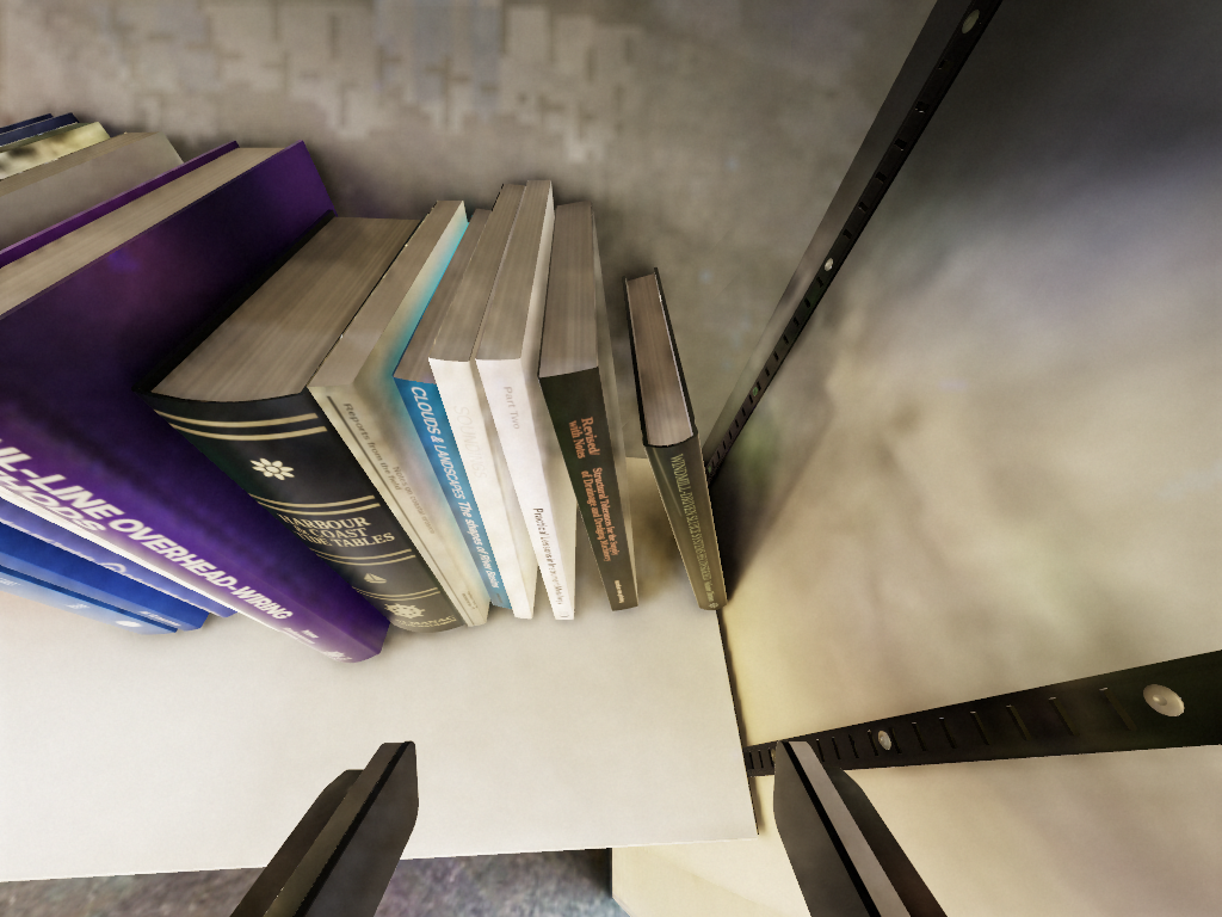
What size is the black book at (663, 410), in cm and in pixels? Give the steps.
Physical span ≈ 24.9 cm
Edges: (633, 279), (710, 609)
Span in pixels = √((710 - 633)² + (609 - 279)²) = 339 px
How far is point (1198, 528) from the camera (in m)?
0.099
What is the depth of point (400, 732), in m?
0.261
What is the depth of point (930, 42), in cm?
18.9
